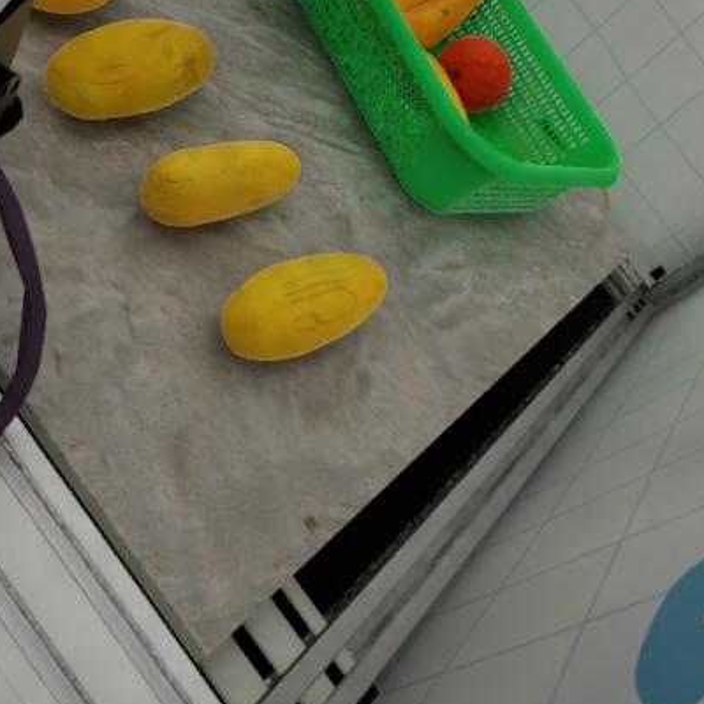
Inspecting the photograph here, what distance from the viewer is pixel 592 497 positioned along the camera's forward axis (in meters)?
0.46

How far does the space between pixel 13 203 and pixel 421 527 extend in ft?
1.13

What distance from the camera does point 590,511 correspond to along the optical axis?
436mm

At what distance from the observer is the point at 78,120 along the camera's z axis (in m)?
0.45

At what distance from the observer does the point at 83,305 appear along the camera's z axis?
0.40 metres

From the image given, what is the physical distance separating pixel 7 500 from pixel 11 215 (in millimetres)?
152

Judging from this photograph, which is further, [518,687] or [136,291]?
[136,291]

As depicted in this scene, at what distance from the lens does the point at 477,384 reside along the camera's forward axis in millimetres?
545

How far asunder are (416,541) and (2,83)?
35.4 cm

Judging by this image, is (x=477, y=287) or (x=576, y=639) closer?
(x=576, y=639)

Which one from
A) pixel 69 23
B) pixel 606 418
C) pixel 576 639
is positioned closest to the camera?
pixel 576 639

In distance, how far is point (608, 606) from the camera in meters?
0.32

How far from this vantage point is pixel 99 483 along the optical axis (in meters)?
0.36

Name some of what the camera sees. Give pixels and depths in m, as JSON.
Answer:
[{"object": "green plastic basket", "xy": [462, 161], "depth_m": 0.550}, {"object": "elongated yellow fruit", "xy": [145, 66], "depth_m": 0.441}, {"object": "orange-red round fruit", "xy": [469, 57], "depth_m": 0.686}]

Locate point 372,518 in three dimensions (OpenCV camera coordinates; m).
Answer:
(0.016, 0.108, 0.488)

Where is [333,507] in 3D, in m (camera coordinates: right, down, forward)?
(-0.008, 0.086, 0.420)

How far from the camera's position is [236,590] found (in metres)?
0.37

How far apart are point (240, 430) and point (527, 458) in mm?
276
